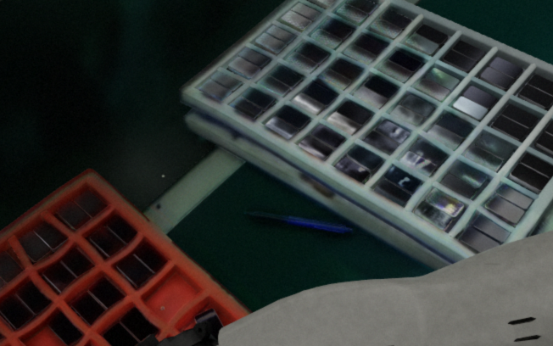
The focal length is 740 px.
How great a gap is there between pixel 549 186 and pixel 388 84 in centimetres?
25.3

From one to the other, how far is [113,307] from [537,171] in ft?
1.774

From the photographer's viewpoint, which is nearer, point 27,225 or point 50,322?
point 50,322

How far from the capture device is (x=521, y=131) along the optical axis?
969 millimetres

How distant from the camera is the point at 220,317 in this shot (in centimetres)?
84.9

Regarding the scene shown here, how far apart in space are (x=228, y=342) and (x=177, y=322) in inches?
15.83

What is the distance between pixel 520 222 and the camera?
34.60 inches

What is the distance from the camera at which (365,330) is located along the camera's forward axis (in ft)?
1.346

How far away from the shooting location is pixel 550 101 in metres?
1.000

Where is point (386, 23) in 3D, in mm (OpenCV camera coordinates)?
(162, -221, 1098)

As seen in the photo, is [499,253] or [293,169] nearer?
[499,253]

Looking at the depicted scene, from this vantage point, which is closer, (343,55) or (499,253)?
(499,253)

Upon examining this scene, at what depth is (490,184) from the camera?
0.912 m

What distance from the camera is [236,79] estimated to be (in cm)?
103.1

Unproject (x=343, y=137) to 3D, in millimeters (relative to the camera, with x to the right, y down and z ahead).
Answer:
(88, -46, 966)

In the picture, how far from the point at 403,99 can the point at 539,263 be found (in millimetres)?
634

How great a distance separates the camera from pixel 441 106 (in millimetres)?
991

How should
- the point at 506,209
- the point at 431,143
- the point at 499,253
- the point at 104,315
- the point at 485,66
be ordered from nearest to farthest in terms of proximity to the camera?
the point at 499,253
the point at 104,315
the point at 506,209
the point at 431,143
the point at 485,66

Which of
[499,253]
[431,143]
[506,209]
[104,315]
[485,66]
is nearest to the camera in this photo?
[499,253]

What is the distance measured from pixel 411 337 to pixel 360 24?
2.521 feet

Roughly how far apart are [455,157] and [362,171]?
0.394 ft

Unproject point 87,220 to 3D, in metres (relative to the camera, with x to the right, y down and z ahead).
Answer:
(-0.235, 0.059, 0.919)

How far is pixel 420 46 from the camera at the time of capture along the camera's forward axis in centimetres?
106.8
